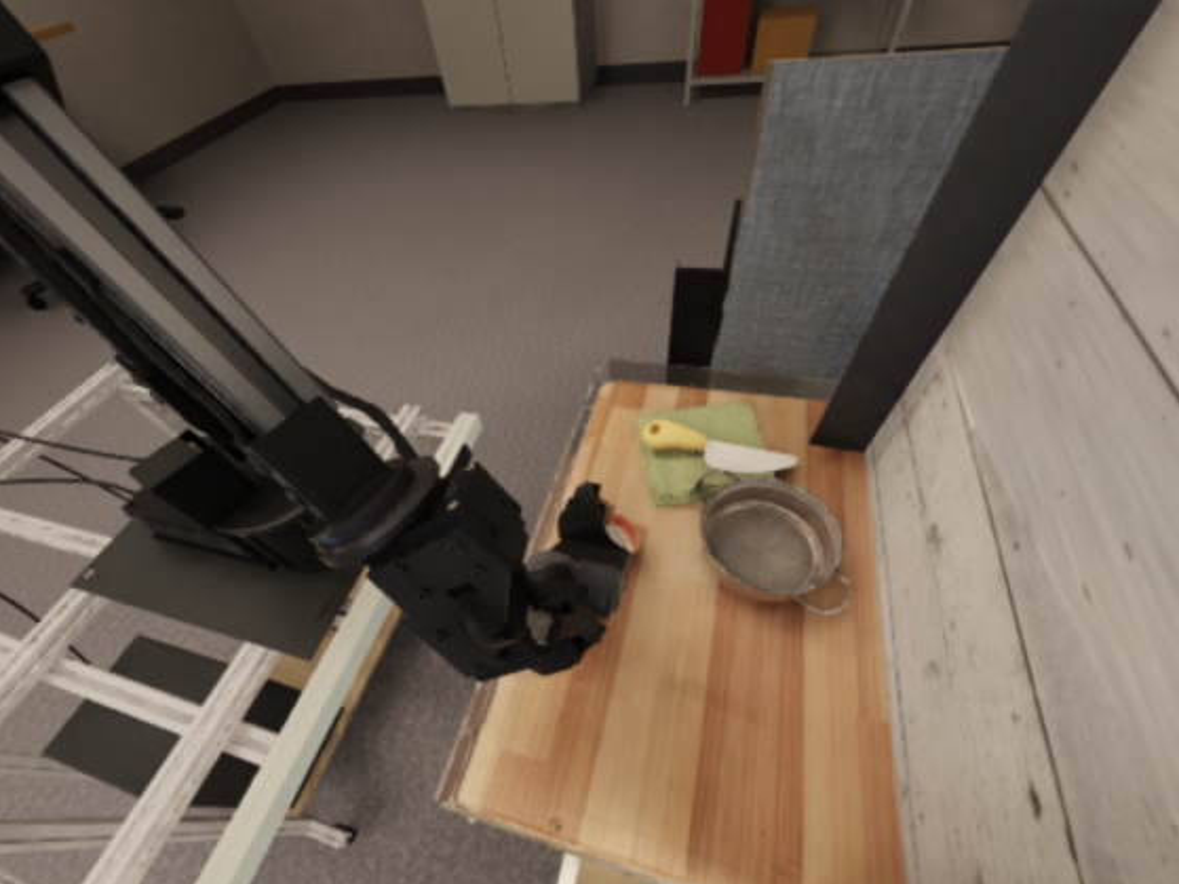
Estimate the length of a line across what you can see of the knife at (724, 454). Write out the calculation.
Real size ≈ 12.4 cm
Edge pixels: (641, 431), (781, 470)
Apparent size = √((781 - 641)² + (470 - 431)²) = 145 px
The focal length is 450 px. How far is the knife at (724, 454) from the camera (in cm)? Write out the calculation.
Distance from the camera = focal length · real size / apparent size = 450 · 12.4 / 145 = 38.5 cm
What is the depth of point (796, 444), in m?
0.41
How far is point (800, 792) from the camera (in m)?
0.27
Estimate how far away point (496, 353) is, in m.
1.51
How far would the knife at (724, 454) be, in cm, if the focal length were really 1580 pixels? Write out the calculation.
Distance from the camera = focal length · real size / apparent size = 1580 · 12.4 / 145 = 135.1 cm
